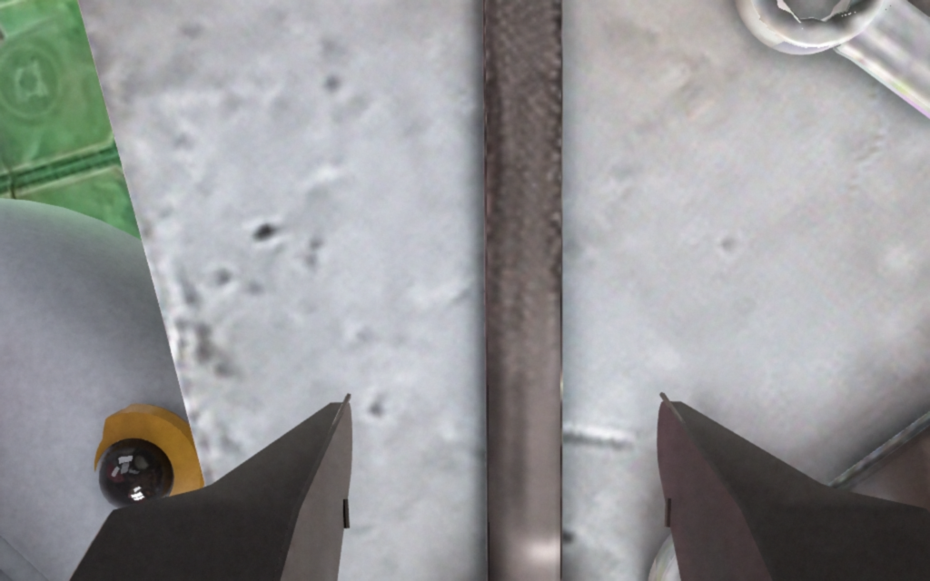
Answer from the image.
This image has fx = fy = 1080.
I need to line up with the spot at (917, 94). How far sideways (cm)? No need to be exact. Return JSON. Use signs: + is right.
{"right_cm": 5}
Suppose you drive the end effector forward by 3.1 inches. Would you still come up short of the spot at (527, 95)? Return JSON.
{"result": false}
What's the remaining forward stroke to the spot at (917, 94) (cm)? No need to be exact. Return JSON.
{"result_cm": 4}
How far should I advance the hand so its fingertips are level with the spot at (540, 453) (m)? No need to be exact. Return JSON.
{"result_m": 0.04}
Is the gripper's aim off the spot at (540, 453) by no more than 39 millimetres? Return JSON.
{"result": true}
